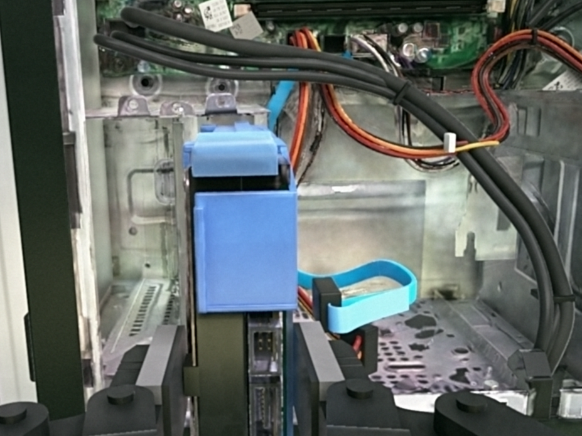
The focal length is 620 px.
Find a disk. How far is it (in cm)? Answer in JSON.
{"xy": [243, 209], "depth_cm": 13.4}
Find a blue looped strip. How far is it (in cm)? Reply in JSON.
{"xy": [323, 310], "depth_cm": 23.1}
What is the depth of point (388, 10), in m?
0.369
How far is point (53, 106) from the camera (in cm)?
23.7
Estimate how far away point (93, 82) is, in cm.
37.2
